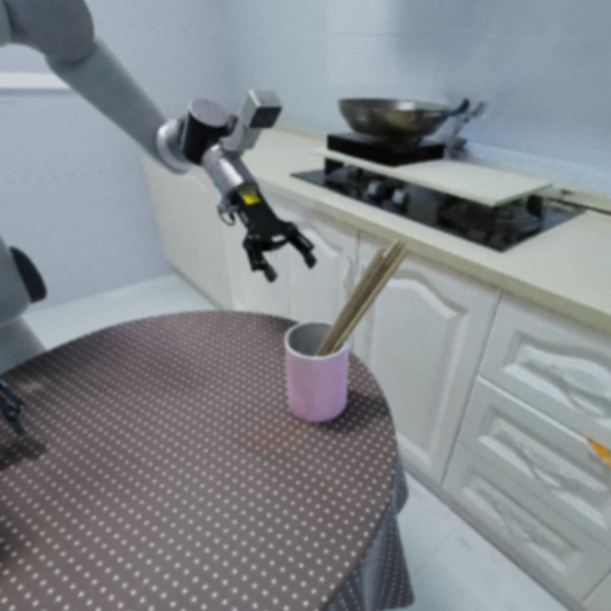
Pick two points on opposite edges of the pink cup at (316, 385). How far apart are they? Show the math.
Real size ≈ 13.6 cm
Endpoints: (316, 321), (316, 421)
Size in the image = 421 − 321 = 100 px
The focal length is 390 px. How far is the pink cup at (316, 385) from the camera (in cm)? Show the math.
Distance = focal length × real size ÷ size in the image = 390 × 13.6 ÷ 100 = 53.0 cm
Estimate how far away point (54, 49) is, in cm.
58.9
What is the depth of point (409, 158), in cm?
110.2
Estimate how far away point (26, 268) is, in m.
0.67
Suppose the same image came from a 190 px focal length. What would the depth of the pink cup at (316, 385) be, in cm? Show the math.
Distance = focal length × real size ÷ size in the image = 190 × 13.6 ÷ 100 = 25.8 cm
